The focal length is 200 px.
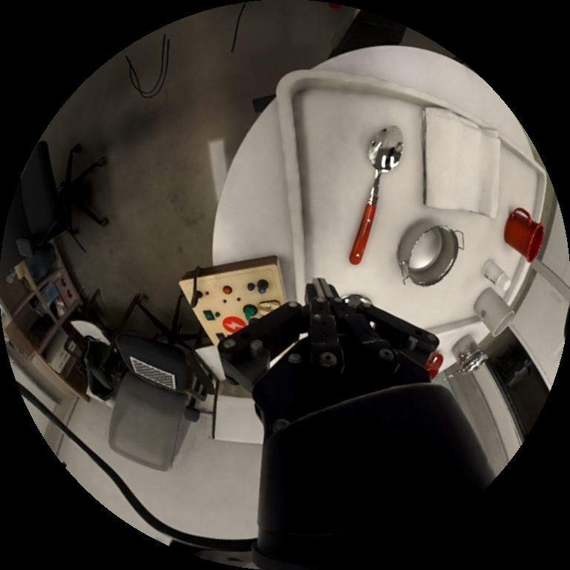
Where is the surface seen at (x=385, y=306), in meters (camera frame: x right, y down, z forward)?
(0.181, 0.039, 0.322)

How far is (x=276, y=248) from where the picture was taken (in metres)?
0.265

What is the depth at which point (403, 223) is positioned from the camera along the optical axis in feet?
0.771

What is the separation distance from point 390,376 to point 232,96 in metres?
1.087

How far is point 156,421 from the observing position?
0.817 metres

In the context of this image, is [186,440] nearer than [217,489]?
No

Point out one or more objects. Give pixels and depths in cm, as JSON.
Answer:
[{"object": "silver pot", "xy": [438, 242], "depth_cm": 24.6}, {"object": "office chair", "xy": [144, 405], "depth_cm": 85.0}, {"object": "desk chair", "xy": [79, 205], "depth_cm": 66.5}, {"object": "red-handled utensil", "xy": [390, 157], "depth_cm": 18.2}, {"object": "white folded cloth", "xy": [451, 165], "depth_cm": 15.8}, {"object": "white mug", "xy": [497, 307], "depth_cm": 25.7}]

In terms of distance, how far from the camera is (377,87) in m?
0.121

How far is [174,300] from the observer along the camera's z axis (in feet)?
4.119

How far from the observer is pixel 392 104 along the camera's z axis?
0.143 meters

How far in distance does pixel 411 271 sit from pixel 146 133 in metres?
1.269

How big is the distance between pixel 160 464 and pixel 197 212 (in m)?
1.505

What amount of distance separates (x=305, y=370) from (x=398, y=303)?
1.031 feet

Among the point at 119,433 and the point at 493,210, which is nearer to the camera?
the point at 493,210

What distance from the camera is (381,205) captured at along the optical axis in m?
0.223

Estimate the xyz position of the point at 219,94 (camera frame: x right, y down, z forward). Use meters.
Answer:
(-0.308, -0.891, 0.576)

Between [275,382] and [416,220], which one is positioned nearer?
[275,382]

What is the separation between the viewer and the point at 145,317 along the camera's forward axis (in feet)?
4.473
